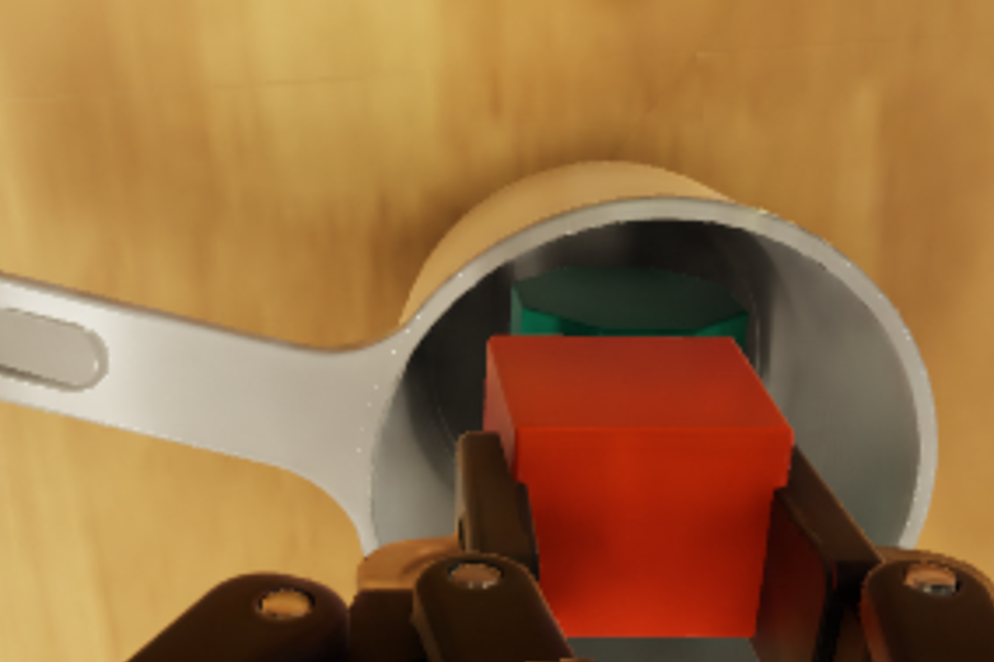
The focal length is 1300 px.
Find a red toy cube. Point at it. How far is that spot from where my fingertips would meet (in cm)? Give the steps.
Where the fingertips would meet: at (619, 500), depth ≈ 17.2 cm
Red toy cube: at (652, 502), depth ≈ 15.3 cm
Ahead = object depth − fingertip depth = 15.3 − 17.2 = -1.9 cm
Right of the fingertips ≈ 0.1 cm
Down from the fingertips ≈ 0.0 cm
Straight-line distance = √(ahead² + right² + down²) = √((-1.9)² + 0.1² + 0.0²) = 1.9 cm
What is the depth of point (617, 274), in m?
0.232
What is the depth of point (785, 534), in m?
0.147
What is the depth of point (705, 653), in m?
0.221
